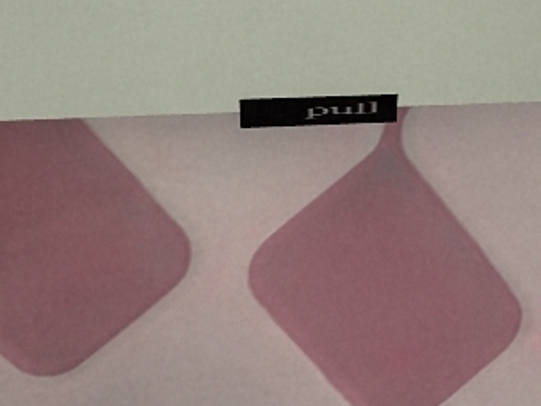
- the spot at 242,68 observed depth (cm): 14
- the spot at 239,102 camera distance (cm): 14
- camera-to-spot at 452,63 distance (cm): 14
- distance the spot at 331,68 to the spot at 242,68 (cm): 2
- estimated depth of the spot at 96,68 (cm): 14
